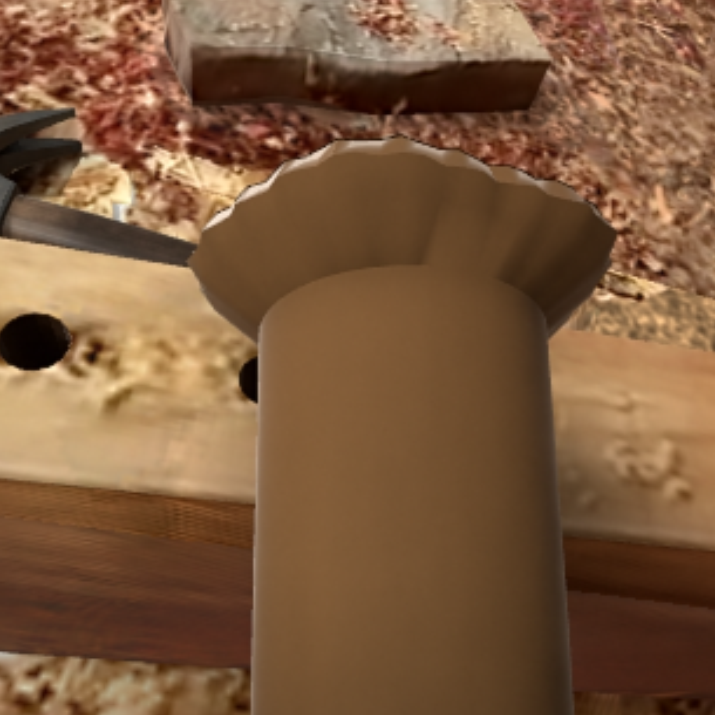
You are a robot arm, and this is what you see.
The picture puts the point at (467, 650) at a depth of 6.3 cm.
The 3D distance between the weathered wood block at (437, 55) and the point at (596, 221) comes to 38.4 cm.
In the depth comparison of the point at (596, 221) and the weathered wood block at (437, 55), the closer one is the point at (596, 221).
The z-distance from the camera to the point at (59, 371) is 12.0 cm.
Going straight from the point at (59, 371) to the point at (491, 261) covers 7.4 cm.
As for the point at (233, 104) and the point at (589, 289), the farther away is the point at (233, 104).
